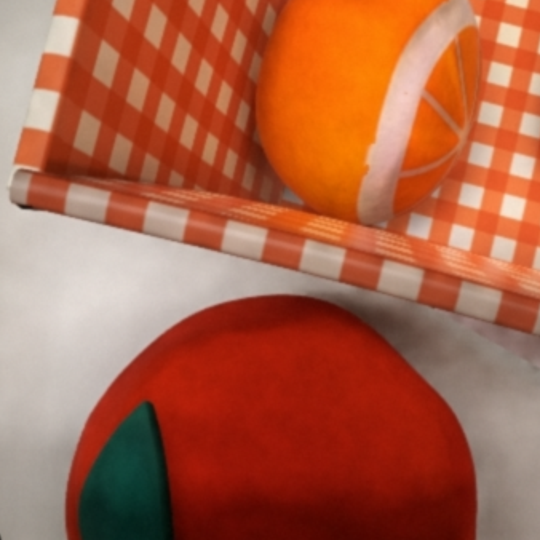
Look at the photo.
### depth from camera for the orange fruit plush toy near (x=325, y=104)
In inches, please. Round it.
The depth is 6 inches.

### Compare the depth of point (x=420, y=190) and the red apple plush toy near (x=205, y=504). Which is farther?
Point (x=420, y=190) is the more distant one.

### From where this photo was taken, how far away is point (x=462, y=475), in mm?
Around 152 millimetres.

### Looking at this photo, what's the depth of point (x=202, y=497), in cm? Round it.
That's 13 centimetres.

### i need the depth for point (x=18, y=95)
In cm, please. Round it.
Looks like 22 centimetres.

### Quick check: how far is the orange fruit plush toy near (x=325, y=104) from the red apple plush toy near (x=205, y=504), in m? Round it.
approx 0.07 metres

